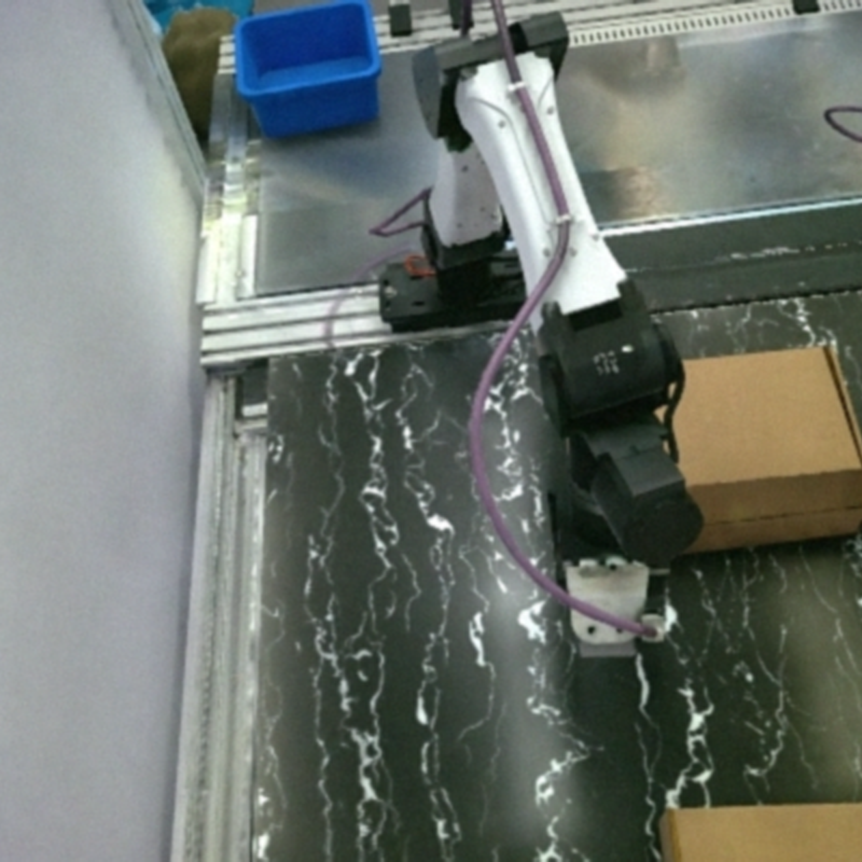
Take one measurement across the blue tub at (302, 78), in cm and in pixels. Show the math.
True size ≈ 18.9 cm
Edges: (237, 81), (381, 56)
Apparent size = √((381 - 237)² + (81 - 56)²) = 146 px
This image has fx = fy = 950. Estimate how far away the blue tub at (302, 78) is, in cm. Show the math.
Distance from the camera = focal length × true size / apparent size = 950 × 18.9 / 146 = 123.0 cm
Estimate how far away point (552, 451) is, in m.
0.986
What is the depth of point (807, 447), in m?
0.888
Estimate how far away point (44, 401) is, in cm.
74.8
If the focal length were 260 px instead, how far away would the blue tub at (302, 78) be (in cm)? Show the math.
Distance from the camera = focal length × true size / apparent size = 260 × 18.9 / 146 = 33.7 cm
